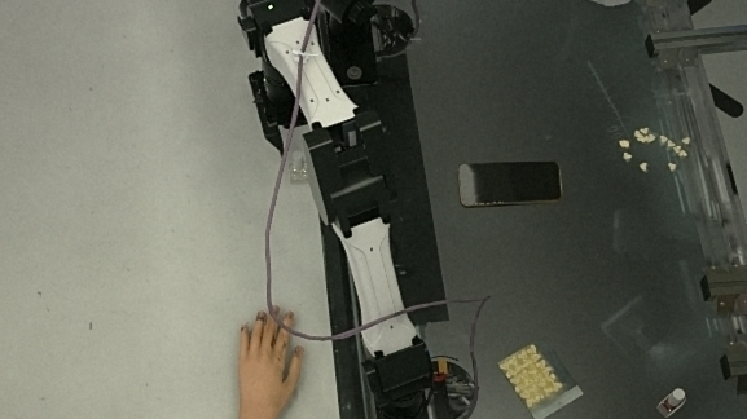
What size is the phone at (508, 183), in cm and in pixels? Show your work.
True size ≈ 15.4 cm
Edge pixels: (458, 186), (561, 181)
Size in pixels = √((561 - 458)² + (186 - 181)²) = 103 px
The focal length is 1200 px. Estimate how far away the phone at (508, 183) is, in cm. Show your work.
Distance from the camera = focal length · true size / size in pixels = 1200 · 15.4 / 103 = 179.4 cm
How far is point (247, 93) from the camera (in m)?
1.871
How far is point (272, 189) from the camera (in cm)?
180.7
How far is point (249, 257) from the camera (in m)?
1.765
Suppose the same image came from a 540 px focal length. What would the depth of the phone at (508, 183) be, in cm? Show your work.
Distance from the camera = focal length · true size / size in pixels = 540 · 15.4 / 103 = 80.7 cm
